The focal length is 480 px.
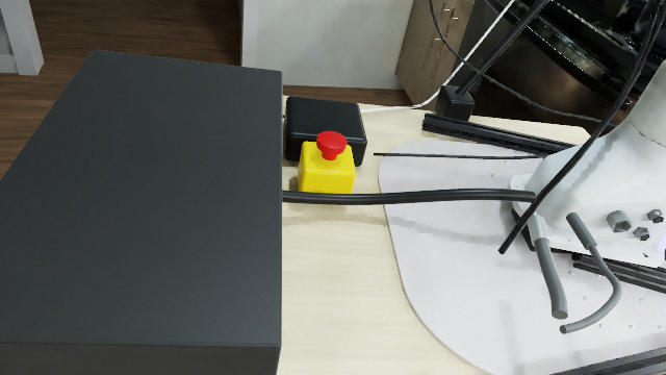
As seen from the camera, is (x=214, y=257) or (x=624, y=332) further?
(x=624, y=332)

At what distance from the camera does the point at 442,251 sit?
62.2 cm

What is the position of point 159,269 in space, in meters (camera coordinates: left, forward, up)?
(0.153, 0.426, -0.072)

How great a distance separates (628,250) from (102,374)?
60.8 centimetres

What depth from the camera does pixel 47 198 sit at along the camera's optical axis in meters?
0.467

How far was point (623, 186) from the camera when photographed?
22.83 inches

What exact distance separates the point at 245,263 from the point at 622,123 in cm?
50.5

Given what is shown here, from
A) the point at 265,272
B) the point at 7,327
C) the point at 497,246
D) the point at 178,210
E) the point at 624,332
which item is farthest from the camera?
the point at 497,246

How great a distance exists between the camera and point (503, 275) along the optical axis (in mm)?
607

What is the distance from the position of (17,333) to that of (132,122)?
0.293 metres

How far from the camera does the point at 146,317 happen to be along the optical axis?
1.272ft

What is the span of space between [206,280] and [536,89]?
1154 millimetres

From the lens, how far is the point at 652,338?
568 millimetres

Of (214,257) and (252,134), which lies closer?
(214,257)

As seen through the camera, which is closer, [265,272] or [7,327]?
[7,327]

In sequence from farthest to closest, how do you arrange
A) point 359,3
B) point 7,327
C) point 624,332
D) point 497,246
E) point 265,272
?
point 359,3, point 497,246, point 624,332, point 265,272, point 7,327

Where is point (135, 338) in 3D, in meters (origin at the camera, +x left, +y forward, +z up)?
(0.152, 0.373, -0.116)

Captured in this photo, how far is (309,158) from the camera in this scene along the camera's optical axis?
637mm

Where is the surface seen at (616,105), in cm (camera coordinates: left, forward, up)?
(-33.8, 57.4, 9.7)

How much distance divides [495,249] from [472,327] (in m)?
0.141

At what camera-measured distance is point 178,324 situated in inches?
15.26

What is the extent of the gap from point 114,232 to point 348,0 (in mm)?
2154

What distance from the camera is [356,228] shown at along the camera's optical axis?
637mm
